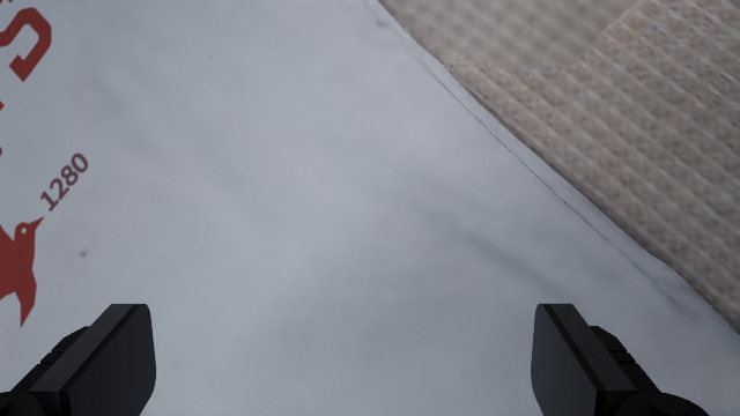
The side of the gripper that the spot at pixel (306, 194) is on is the left.
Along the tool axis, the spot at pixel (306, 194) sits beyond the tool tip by 0.164 m.
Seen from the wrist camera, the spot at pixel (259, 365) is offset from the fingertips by 0.048 m left.
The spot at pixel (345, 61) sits 0.191 m from the gripper's fingertips.
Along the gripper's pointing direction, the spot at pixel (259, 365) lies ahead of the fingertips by 0.140 m.
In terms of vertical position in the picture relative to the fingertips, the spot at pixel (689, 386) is further down.
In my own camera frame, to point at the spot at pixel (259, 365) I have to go down.
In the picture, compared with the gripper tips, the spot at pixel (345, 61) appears higher.
